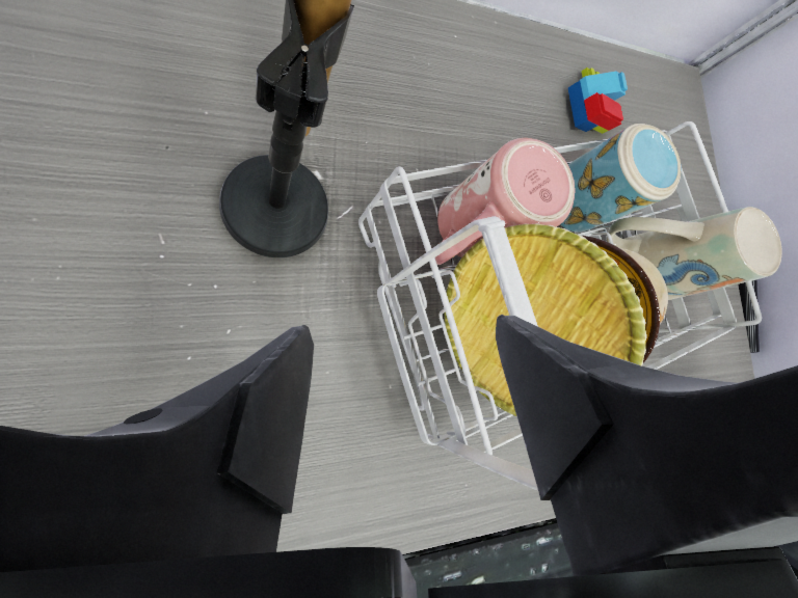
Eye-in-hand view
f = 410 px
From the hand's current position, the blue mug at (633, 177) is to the right.
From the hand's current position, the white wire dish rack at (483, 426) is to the right.
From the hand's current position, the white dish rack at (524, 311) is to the right.
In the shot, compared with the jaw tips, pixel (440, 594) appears lower.
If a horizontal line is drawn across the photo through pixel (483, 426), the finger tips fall above it.
